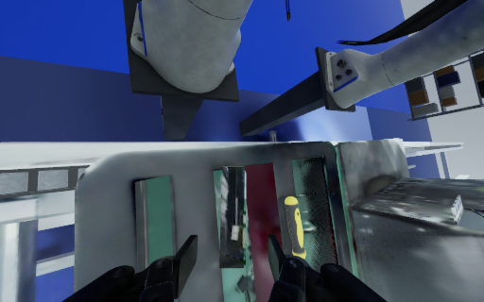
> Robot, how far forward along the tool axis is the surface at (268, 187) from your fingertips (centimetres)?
About 10.6cm, forward only.
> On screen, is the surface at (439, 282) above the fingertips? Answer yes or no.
No.
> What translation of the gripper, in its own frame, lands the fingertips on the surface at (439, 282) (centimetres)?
The gripper should go 31.5cm right, 10.9cm down and 10.8cm forward.
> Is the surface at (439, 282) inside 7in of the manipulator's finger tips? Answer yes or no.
No.
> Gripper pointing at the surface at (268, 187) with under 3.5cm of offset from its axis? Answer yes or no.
No.
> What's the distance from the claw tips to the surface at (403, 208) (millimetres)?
Around 356mm to the surface at (403, 208).
